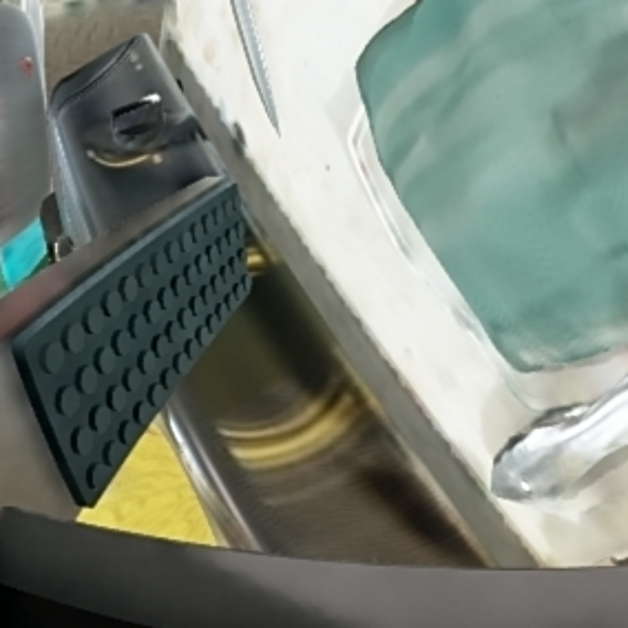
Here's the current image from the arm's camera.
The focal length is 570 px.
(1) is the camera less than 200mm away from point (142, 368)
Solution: Yes.
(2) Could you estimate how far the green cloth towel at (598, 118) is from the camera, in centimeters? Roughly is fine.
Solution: From the lens, the green cloth towel at (598, 118) is about 14cm away.
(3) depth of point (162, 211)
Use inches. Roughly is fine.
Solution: Measured from the camera, point (162, 211) is 3in away.
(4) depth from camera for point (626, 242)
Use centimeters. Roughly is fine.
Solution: The range from the camera to point (626, 242) is 15cm.
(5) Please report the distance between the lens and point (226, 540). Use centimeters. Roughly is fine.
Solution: The z-distance from the camera to point (226, 540) is 29cm.
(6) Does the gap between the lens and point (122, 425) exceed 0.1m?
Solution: No.
